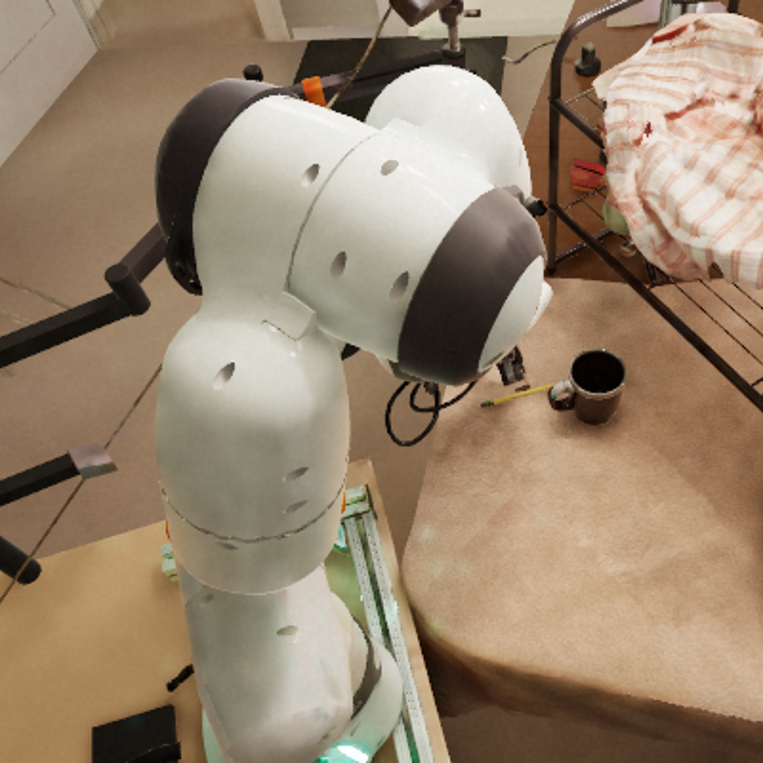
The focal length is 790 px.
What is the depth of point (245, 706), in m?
0.52
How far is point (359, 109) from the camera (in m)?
2.76
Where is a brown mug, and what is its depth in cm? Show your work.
Pixel: (596, 382)
Edges: (575, 415), (608, 350)
Size in pixels = √((608 - 575)² + (415 - 350)²) = 73 px
Actual size ≈ 10.1 cm
Depth = focal length × actual size / size in pixels = 790 × 10.1 / 73 = 109.3 cm
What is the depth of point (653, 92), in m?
0.92
